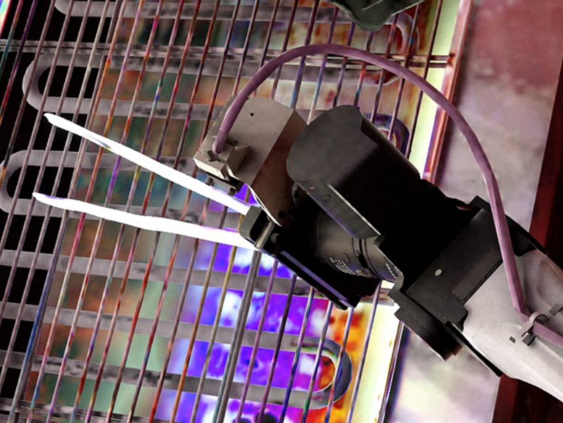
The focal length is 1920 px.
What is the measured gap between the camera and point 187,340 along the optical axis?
5.227 ft

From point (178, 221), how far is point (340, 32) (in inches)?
13.13

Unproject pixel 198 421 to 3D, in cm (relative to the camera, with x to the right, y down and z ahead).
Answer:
(-6.8, 17.0, 156.0)

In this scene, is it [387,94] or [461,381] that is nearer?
[461,381]

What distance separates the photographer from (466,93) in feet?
4.559

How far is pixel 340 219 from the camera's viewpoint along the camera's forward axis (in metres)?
1.137

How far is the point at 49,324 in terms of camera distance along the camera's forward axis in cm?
165.1

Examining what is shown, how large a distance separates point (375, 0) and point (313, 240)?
166 millimetres

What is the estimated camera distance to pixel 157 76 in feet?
5.612

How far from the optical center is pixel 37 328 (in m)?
1.455

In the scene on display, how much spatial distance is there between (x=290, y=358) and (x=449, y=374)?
264 millimetres

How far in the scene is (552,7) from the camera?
139.0 centimetres

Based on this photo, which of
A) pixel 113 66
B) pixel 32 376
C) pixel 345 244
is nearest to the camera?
pixel 345 244

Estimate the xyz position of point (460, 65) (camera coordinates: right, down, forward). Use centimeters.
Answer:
(13.0, -10.6, 140.1)

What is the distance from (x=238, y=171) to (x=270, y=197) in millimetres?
30

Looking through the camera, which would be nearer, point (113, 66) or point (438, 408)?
point (438, 408)

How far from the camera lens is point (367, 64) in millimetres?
1425

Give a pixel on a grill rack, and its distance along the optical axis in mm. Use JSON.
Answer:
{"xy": [183, 55], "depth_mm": 1487}
